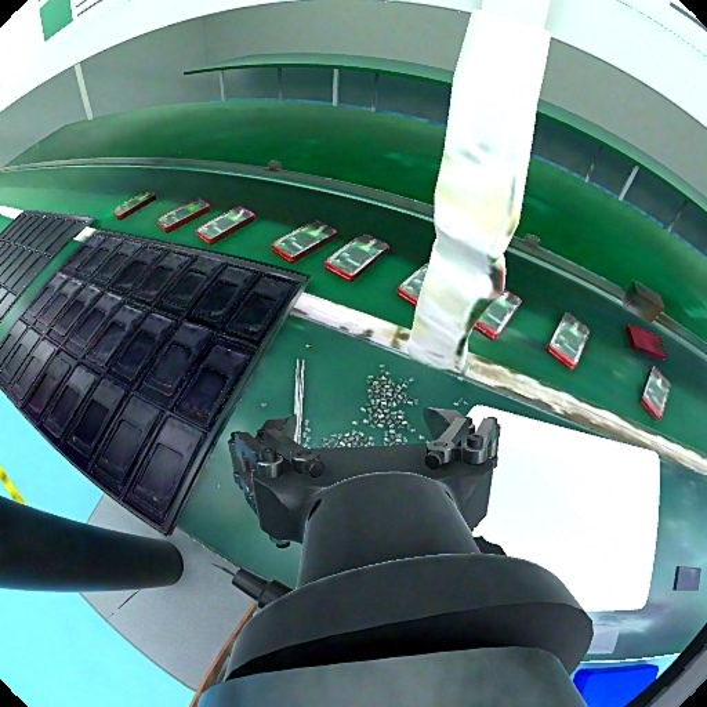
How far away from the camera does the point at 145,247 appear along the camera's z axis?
0.55 meters

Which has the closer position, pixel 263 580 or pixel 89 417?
pixel 263 580

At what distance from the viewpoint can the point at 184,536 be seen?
684mm

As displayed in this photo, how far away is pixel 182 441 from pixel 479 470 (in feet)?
1.16

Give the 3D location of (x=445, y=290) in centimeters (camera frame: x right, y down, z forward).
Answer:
(9.4, -6.5, 32.7)

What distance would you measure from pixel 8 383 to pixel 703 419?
4.562 ft

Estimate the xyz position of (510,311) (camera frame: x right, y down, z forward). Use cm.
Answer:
(26.5, -7.1, 51.5)

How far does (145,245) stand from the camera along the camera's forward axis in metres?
0.55

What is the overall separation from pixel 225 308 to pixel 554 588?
1.631 ft

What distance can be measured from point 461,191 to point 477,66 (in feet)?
0.34

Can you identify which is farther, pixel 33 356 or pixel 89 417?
pixel 33 356

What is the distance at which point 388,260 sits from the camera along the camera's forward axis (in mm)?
584

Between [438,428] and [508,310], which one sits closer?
[438,428]

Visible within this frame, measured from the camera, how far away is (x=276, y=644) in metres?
0.03

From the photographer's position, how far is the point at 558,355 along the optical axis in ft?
1.55

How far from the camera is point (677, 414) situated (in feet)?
1.41

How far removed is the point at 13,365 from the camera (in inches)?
15.05
